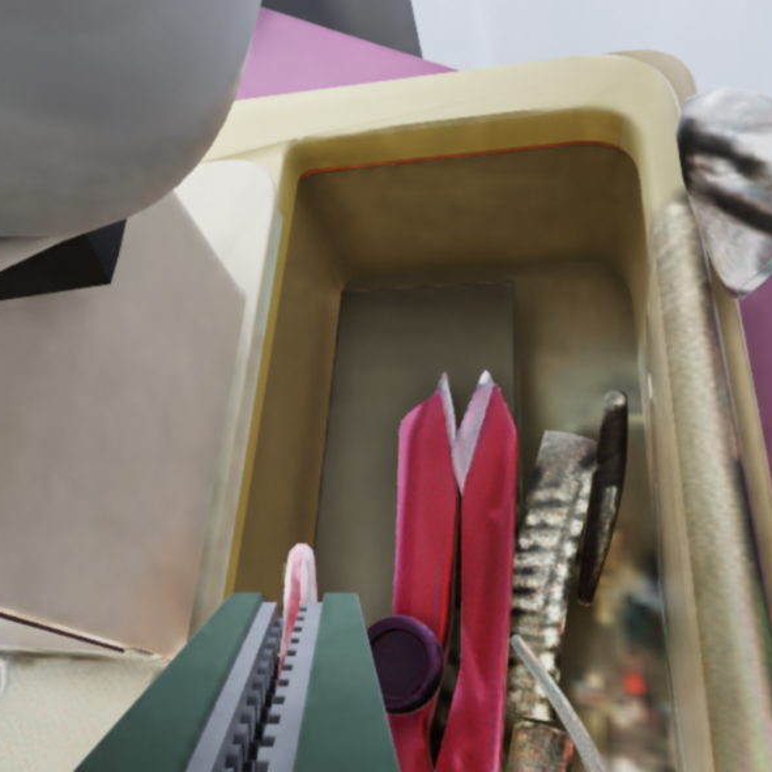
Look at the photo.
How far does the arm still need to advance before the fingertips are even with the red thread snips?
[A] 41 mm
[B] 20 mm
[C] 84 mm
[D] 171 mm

C

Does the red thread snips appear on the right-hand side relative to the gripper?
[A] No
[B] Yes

B

